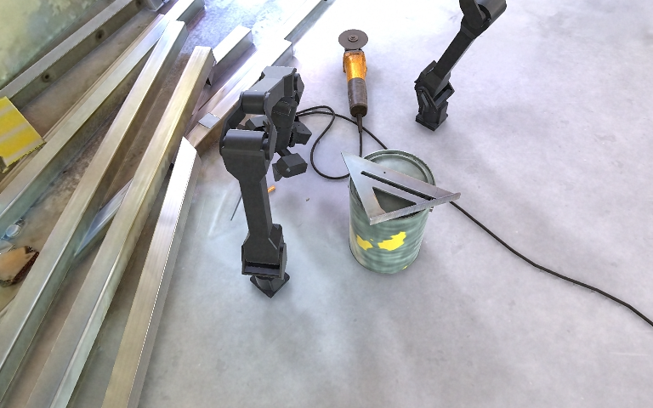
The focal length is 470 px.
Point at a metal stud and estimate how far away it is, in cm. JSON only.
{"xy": [124, 365], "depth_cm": 87.0}
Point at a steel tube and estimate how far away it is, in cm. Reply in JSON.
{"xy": [52, 277], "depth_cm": 99.8}
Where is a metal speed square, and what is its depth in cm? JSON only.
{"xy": [376, 213], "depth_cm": 83.5}
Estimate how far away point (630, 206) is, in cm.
110.2
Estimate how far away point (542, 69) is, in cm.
136.5
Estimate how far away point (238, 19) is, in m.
1.555
